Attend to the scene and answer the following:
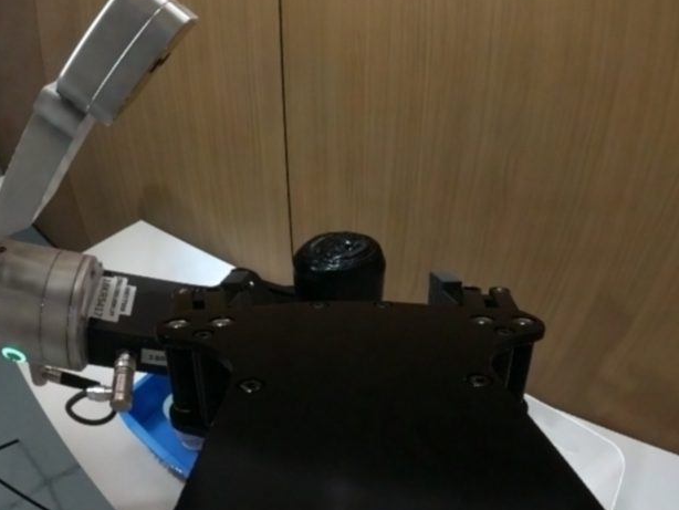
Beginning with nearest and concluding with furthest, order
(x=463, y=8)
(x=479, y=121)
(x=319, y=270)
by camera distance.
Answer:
(x=319, y=270) < (x=463, y=8) < (x=479, y=121)

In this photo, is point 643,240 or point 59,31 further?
point 59,31

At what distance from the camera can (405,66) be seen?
42.6 centimetres

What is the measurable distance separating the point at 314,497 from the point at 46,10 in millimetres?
1525

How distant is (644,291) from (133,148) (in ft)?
3.547

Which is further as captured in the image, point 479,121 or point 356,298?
point 479,121

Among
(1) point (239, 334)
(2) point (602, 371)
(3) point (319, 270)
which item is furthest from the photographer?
(2) point (602, 371)

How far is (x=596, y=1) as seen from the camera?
0.268m

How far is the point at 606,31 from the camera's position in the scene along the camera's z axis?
0.279 metres

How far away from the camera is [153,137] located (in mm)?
792

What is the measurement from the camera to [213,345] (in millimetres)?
69

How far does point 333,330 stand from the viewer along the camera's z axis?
7.9 cm

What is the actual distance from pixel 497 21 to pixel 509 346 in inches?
15.87

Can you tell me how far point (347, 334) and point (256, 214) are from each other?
0.660 m

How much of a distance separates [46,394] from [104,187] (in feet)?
2.596

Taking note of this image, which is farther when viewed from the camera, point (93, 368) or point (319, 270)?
point (93, 368)

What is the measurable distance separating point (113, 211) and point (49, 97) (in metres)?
1.240

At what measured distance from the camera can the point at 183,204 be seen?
844mm

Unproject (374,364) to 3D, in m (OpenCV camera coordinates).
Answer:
(0.006, 0.019, 0.064)

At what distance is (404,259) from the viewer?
0.570m

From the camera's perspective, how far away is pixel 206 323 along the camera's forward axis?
8.1 cm

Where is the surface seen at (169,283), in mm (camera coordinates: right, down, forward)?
(-86, 15, 183)

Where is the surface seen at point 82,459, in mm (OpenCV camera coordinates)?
(-377, 302, 422)
